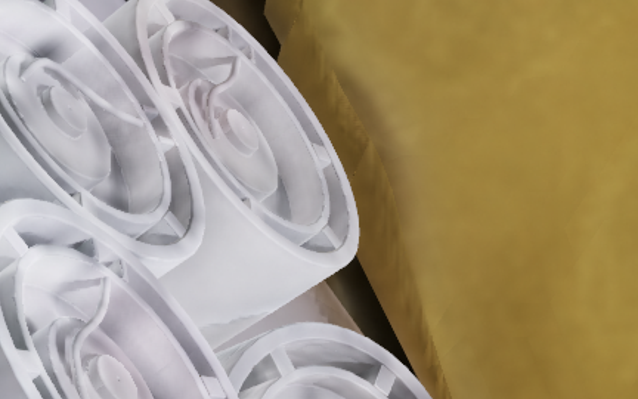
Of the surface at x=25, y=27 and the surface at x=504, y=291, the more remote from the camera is the surface at x=504, y=291.
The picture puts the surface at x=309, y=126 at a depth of 50 cm.
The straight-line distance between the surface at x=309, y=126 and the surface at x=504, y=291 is 9 cm.
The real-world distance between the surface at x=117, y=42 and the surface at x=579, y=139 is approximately 14 cm.
